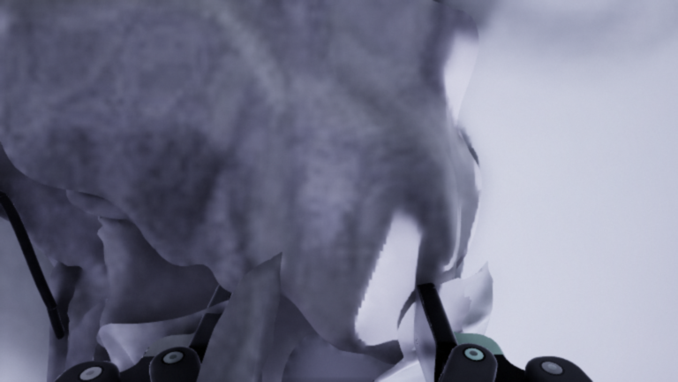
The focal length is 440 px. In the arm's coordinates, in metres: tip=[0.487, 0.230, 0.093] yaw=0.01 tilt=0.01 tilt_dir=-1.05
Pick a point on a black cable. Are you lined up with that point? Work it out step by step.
Black cable: pixel (7, 204)
Where the gripper would land: (329, 235)
Error right in the image ≈ -0.123 m
Error up in the image ≈ 0.033 m
Image right, in the arm's axes = (cos(yaw), sin(yaw)) = (cos(0.01), sin(0.01)) = (1.000, 0.010)
Image up, in the arm's axes = (-sin(yaw), cos(yaw)) = (-0.010, 1.000)
Move = error right * image right + error up * image up = -0.123 * (1.000, 0.010) + 0.033 * (-0.010, 1.000) = (-0.123, 0.032) m
Target = tip + move = (0.487, 0.230) + (-0.123, 0.032) = (0.364, 0.262) m
Distance to move = sqrt((-0.123)^2 + 0.032^2) = 0.127 m
Lined up (within 0.02 m)? 0.127 >= 0.02, so no
